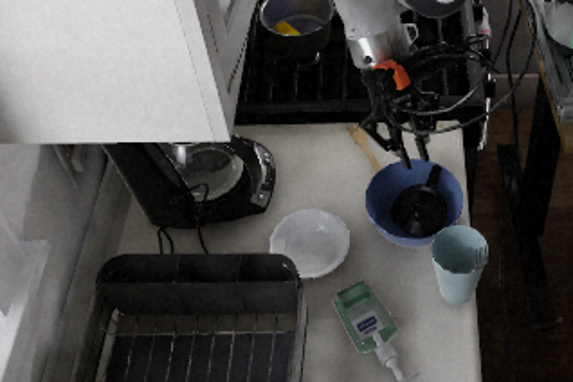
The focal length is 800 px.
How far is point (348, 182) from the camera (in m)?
1.505
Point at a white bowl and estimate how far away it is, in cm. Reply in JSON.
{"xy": [328, 244], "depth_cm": 141.1}
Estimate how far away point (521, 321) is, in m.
2.271
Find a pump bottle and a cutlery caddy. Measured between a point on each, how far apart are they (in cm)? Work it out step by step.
Pump bottle: at (368, 321), depth: about 126.5 cm
Cutlery caddy: at (267, 292), depth: about 122.0 cm
Difference across the image: about 16.3 cm
Depth difference = 126.5 - 122.0 = 4.5 cm
Straight-line distance = sqrt(difference across the image^2 + depth difference^2) = sqrt(16.3^2 + 4.5^2) = 16.9 cm
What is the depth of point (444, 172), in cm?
144.5
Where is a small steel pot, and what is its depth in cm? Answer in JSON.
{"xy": [294, 11], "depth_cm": 176.1}
